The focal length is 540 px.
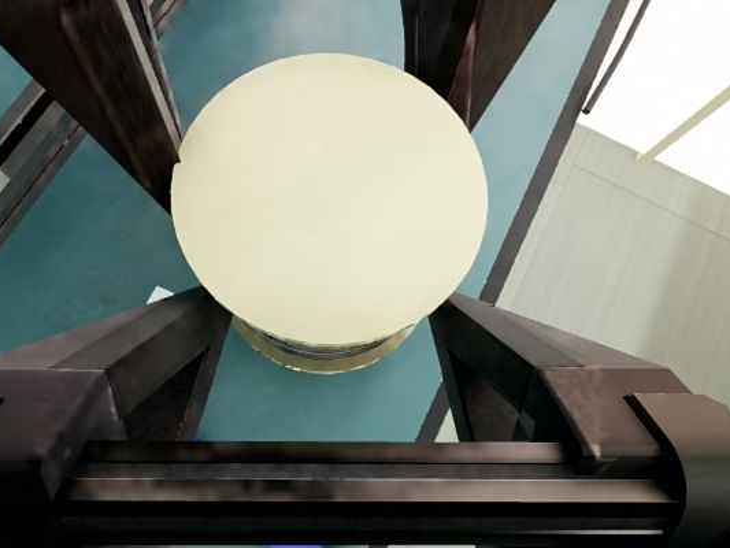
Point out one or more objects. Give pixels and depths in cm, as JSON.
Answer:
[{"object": "cream cylinder", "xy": [319, 158], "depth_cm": 13.8}]

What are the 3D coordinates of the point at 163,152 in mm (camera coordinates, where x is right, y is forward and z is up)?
(-49, 129, 30)

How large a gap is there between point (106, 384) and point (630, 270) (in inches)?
44.43

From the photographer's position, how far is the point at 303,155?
0.138 m

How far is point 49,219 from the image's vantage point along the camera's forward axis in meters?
0.228

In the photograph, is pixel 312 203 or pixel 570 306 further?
pixel 570 306

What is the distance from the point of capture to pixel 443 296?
131 mm

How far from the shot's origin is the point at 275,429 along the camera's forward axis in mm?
215

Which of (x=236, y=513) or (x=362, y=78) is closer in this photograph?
(x=236, y=513)

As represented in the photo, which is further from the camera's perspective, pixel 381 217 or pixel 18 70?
pixel 18 70

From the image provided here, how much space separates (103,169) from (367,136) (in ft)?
0.501

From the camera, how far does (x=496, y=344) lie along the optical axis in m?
0.117

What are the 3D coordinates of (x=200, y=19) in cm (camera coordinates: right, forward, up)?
(-8.2, 26.4, 12.6)

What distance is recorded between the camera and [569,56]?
0.282m

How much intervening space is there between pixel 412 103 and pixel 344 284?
0.054m

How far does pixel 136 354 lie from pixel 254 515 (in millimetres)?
39

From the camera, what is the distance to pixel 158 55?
0.141 meters

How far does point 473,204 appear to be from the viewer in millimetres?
138
